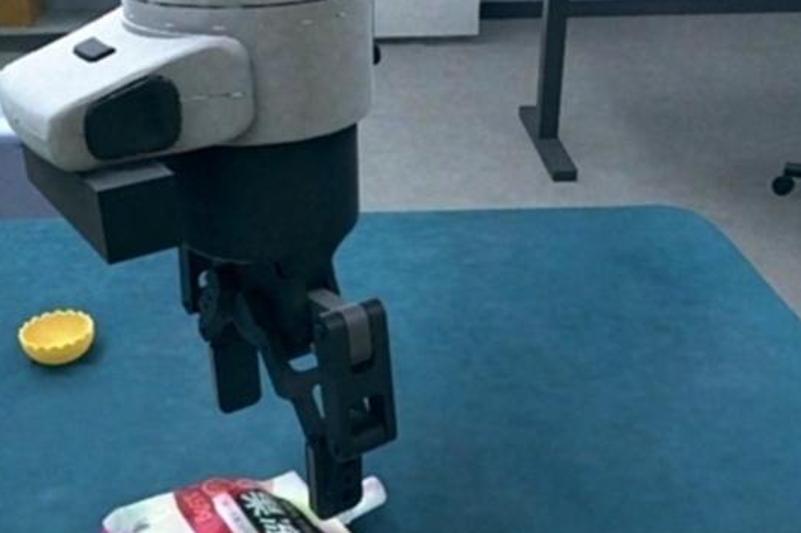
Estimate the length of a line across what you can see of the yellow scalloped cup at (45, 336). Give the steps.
Physical size ~ 4.8 cm
Opposite edges: (20, 336), (92, 336)
Size in pixels = 92 - 20 = 72 px
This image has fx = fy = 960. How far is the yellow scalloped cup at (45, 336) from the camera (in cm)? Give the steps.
Distance from the camera = focal length * physical size / size in pixels = 960 * 4.8 / 72 = 64.0 cm
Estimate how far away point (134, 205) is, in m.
0.30
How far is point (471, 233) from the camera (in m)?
0.80
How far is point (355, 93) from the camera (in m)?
0.34
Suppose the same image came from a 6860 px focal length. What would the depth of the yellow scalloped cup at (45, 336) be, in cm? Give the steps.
Distance from the camera = focal length * physical size / size in pixels = 6860 * 4.8 / 72 = 457.3 cm
